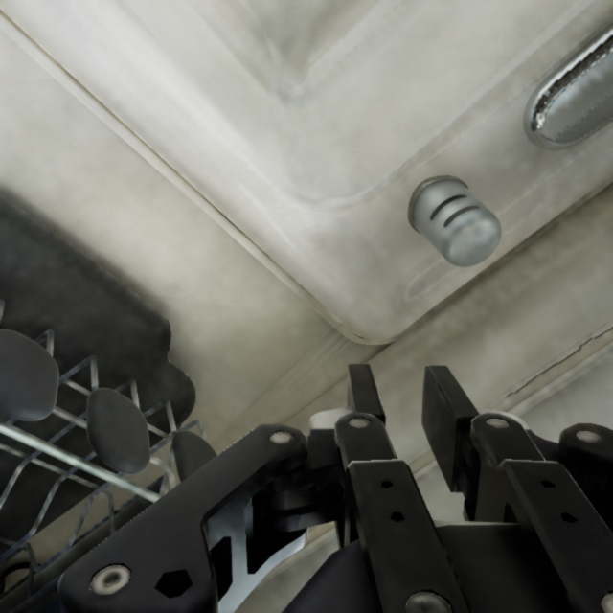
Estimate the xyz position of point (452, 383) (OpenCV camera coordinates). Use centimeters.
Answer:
(4.2, 2.2, 15.2)

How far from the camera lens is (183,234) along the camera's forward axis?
0.353 metres

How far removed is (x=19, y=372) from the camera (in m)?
0.249

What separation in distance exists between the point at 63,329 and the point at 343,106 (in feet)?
0.899

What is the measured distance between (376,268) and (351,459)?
0.293m

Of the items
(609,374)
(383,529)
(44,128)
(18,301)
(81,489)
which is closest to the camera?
(383,529)

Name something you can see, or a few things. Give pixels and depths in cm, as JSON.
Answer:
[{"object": "air gap cap", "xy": [473, 231], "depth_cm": 32.6}]

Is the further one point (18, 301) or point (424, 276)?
point (424, 276)

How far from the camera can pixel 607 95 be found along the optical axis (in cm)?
34.1

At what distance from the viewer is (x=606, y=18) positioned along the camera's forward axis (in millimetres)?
325

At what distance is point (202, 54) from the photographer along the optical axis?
0.353 m

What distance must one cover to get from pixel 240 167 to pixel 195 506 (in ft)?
0.833

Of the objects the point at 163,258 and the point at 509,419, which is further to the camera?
the point at 163,258

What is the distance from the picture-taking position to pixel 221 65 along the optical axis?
1.243 ft

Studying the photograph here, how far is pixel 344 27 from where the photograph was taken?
1.516 ft

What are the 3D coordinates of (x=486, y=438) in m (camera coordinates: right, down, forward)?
(0.040, 0.029, 0.117)

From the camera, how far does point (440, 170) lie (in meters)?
0.360

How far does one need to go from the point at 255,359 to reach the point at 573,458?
0.333m
